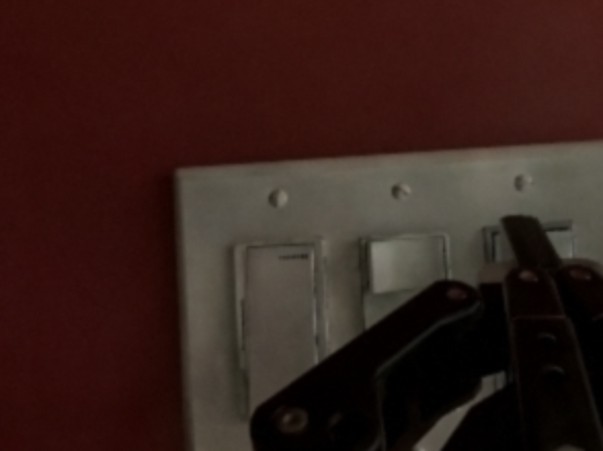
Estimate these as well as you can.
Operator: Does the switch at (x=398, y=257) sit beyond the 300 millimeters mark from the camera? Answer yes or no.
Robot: no
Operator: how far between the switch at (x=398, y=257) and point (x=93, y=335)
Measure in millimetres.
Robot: 121 millimeters
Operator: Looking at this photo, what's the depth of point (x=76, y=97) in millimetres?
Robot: 221 millimeters
